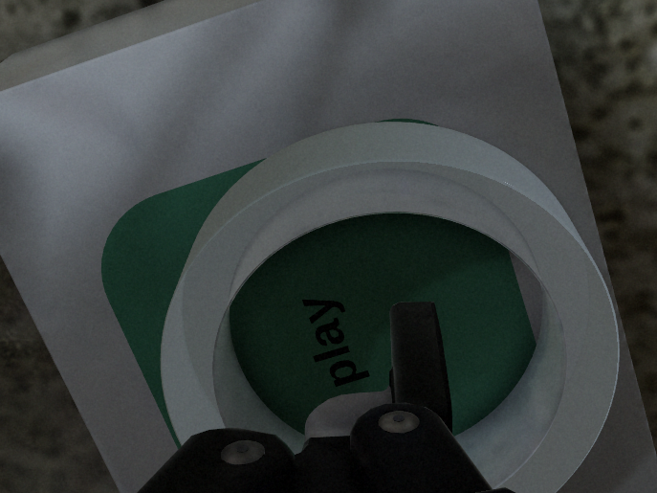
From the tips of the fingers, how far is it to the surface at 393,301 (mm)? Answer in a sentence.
I'd put it at 87 millimetres.
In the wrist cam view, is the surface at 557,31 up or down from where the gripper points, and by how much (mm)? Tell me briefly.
Estimate: 26 millimetres up.
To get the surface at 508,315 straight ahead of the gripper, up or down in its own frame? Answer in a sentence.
Move down.
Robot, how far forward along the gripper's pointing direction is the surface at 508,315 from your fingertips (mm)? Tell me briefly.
Roughly 80 millimetres ahead of the tips.
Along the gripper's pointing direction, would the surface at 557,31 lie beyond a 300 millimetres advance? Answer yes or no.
no
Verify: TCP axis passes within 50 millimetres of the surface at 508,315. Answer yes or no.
yes
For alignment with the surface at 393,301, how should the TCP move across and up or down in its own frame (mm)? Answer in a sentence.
Move 25 millimetres left and 27 millimetres down.
